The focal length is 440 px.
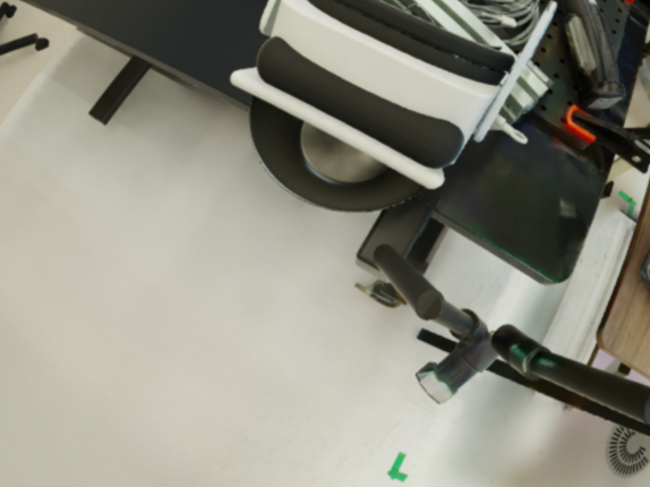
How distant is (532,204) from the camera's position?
1.274 feet

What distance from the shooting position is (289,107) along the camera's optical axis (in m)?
0.323

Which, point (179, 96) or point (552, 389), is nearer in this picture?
point (552, 389)

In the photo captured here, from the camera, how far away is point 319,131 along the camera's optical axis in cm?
40.4

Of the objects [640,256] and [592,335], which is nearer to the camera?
[640,256]

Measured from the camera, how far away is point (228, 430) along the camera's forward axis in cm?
105.0

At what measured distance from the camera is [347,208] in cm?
33.9

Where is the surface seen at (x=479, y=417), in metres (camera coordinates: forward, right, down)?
(1.044, 0.399, 0.458)

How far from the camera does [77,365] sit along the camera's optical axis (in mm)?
1087

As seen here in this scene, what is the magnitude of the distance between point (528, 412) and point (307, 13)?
1126 millimetres

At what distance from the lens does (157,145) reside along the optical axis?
1.219m

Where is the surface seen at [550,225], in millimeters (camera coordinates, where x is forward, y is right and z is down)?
(383, 215, -16)

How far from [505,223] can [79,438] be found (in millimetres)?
1231

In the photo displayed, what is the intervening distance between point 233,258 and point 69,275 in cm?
50.9

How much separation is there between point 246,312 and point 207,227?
0.252m

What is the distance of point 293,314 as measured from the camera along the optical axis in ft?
3.648

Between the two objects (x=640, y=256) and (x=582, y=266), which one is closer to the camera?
(x=640, y=256)
